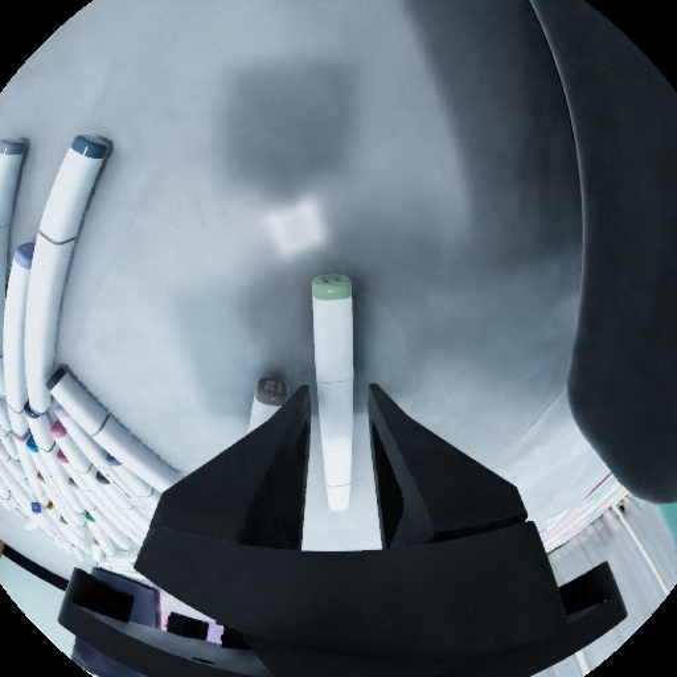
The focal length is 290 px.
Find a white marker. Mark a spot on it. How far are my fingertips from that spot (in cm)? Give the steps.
Where the fingertips would meet: pixel (339, 395), depth ≈ 11.6 cm
White marker: pixel (328, 308), depth ≈ 9.4 cm
Ahead = object depth - fingertip depth = 9.4 - 11.6 = -2.2 cm
Right of the fingertips ≈ -0.4 cm
Down from the fingertips ≈ -3.3 cm
Straight-line distance = √(ahead² + right² + down²) = √((-2.2)² + (-0.4)² + (-3.3)²) = 4.0 cm
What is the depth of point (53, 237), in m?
0.062
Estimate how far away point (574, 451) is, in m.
0.236
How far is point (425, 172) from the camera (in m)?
0.087
